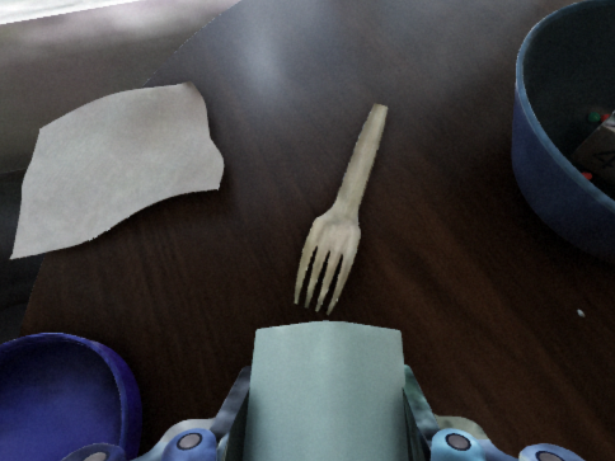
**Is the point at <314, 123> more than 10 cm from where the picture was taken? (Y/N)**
Y

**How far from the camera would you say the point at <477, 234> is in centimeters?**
18.4

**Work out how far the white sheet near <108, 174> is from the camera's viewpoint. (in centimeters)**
21.5

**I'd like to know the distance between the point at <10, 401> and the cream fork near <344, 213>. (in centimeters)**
18.0

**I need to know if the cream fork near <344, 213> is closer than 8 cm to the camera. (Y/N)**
N

